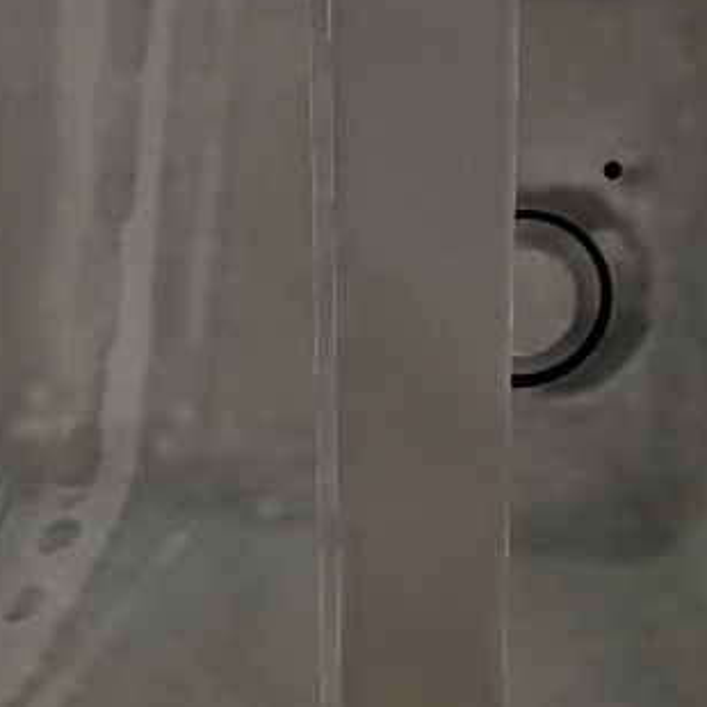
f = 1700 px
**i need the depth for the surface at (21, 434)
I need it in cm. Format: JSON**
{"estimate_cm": 38.1}

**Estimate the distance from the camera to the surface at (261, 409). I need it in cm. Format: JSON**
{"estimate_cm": 38.4}

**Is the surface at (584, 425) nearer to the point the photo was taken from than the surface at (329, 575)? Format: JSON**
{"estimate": false}

